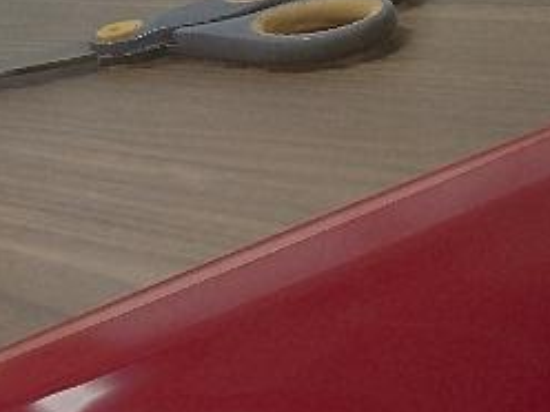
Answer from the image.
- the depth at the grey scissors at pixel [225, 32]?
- 45.8 cm.
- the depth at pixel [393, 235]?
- 9.1 cm.
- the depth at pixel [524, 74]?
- 39.8 cm.
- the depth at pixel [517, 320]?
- 8.3 cm.
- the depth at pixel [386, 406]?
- 7.9 cm.
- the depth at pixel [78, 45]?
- 49.7 cm.
